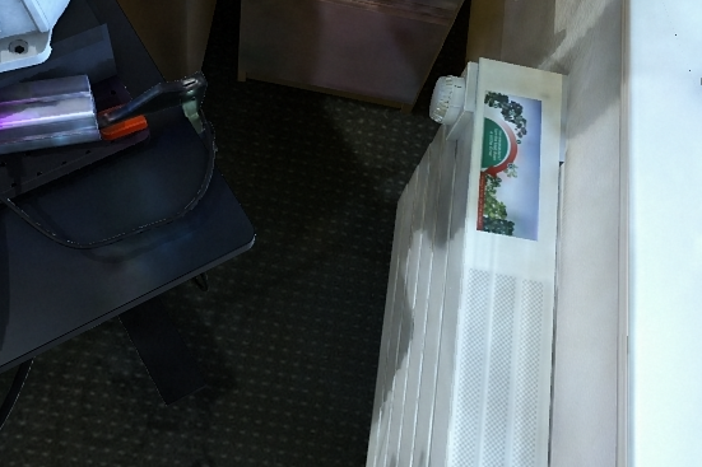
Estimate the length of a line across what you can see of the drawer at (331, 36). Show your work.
Actual span ≈ 38.8 cm
Opposite edges: (241, 19), (434, 57)
Span in pixels = √((434 - 241)² + (57 - 19)²) = 197 px
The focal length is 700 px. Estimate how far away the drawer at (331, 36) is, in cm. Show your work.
Depth = focal length × actual span / span in pixels = 700 × 38.8 / 197 = 137.9 cm
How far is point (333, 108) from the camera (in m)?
1.603
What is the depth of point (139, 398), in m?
1.355
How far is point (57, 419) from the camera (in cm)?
132.7
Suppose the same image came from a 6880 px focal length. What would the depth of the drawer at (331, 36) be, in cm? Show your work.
Depth = focal length × actual span / span in pixels = 6880 × 38.8 / 197 = 1355.0 cm
